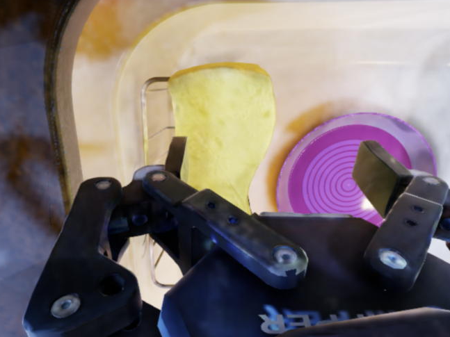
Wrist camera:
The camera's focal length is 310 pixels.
Ignoring sideways offset, the wire sponge holder near (x=160, y=80) is ahead of the fingertips along the tool axis by 2.5 inches.
Expressed in the hand's own frame, the displacement to the point at (x=177, y=89) is 2.0 inches to the left, 0.8 inches up and 1.7 inches forward.
The point at (x=222, y=181) sits 2.2 inches from the gripper's fingertips.
Along the tool axis, the point at (x=359, y=137) sits beyond the tool tip by 7.2 inches.
To bring the tool in line with the wire sponge holder near (x=160, y=80), nudge it left.
Measured left/right from the fingertips, the point at (x=359, y=137) sits 5.7 inches to the right.
In the tool frame, the up-or-down offset from the tool line to the wire sponge holder near (x=160, y=80) is 0.8 inches up.
